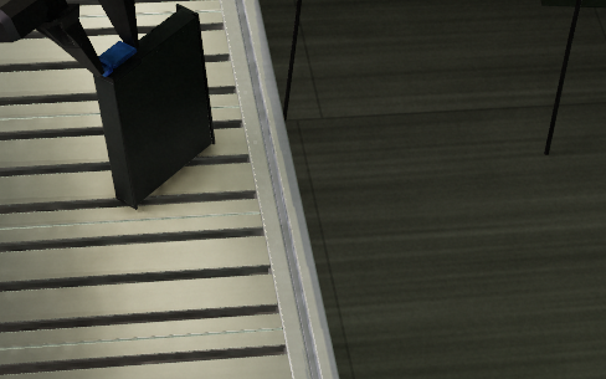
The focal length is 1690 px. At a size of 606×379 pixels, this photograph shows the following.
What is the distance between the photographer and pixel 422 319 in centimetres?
239.6

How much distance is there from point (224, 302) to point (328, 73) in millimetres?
1257

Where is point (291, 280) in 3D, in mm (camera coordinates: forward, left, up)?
(1451, 10, -78)

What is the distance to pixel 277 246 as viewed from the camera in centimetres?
146.9

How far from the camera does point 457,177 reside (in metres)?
2.558

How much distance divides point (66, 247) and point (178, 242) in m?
0.097

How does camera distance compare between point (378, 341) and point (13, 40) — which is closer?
point (13, 40)

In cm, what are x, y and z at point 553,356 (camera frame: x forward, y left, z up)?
(238.9, -35.0, -23.2)

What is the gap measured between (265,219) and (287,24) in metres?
1.250

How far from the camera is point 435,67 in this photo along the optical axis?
8.810 ft

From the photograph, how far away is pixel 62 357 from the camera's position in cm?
137.5

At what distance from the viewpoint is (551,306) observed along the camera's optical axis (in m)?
2.439

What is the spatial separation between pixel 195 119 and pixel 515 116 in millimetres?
1245

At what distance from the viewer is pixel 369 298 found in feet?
7.891

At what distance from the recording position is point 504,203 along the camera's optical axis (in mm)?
2540
